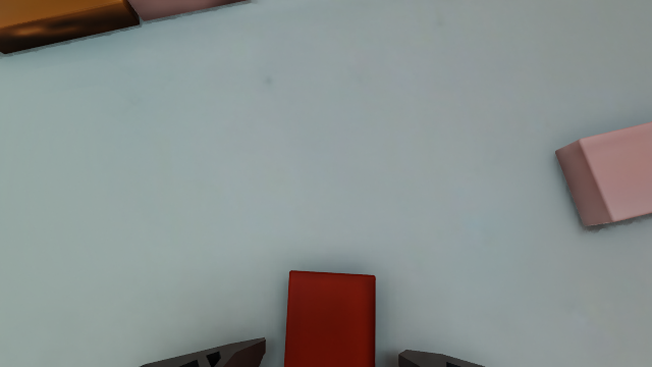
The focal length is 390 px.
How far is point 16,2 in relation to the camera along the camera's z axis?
0.15m

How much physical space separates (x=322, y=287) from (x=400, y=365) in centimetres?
3.2

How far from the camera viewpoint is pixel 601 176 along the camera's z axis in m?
0.12

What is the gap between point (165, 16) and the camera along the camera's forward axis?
159 mm

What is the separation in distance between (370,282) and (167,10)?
0.13 meters

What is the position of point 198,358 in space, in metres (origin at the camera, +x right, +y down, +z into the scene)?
(-0.031, 0.042, 0.094)

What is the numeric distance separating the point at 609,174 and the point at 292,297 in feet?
0.36

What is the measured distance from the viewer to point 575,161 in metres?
0.13

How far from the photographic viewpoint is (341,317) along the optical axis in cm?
11.9

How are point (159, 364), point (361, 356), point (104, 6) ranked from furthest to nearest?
1. point (104, 6)
2. point (361, 356)
3. point (159, 364)

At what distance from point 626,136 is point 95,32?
7.87 inches

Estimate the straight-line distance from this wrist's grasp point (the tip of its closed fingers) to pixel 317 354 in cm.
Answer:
0.6

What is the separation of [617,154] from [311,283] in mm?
108

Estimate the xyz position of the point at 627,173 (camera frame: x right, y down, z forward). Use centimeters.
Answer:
(9.7, -0.3, 12.5)

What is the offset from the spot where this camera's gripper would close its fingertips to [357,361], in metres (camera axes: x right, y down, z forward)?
(0.008, -0.002, 0.002)

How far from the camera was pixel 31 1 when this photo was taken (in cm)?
14.6

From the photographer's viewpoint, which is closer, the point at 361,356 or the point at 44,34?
the point at 361,356

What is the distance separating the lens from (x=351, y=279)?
0.12m

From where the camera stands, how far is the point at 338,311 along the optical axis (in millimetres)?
119

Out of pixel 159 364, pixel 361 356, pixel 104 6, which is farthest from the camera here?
pixel 104 6

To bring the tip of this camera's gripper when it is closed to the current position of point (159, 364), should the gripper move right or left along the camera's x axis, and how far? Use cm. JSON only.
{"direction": "left", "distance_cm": 3.9}

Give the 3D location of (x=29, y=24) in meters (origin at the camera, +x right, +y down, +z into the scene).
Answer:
(-0.111, -0.059, 0.145)

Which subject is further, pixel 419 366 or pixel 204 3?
pixel 204 3

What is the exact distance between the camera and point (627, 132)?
0.13 meters

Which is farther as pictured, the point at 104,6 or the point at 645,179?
the point at 104,6

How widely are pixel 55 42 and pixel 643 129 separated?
0.22 meters

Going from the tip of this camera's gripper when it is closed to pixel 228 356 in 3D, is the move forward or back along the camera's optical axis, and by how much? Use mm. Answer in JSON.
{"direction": "back", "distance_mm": 17}
